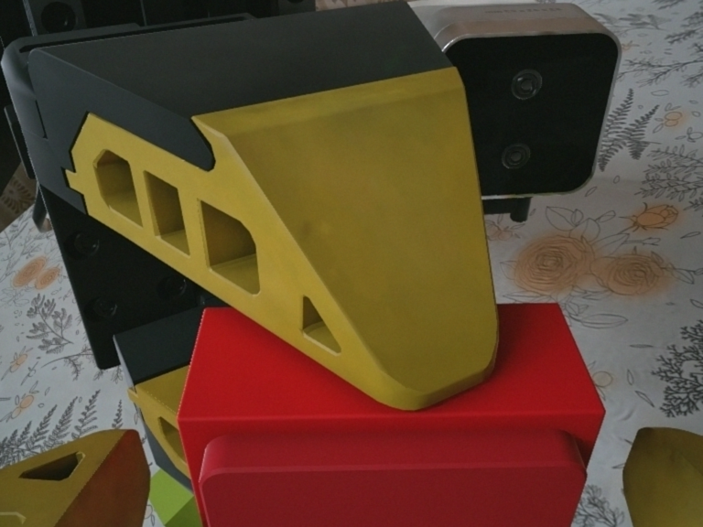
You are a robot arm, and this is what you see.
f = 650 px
* **pixel (511, 327) depth estimate:** 3.3 inches
* **pixel (231, 12)-pixel (168, 518) closer to camera:** Pixel (231, 12)
* **depth at pixel (24, 326):** 21.8 inches
* **pixel (241, 61) camera depth:** 3.3 inches
* **pixel (182, 494) camera range:** 12.3 inches
* **pixel (471, 177) camera range:** 3.1 inches
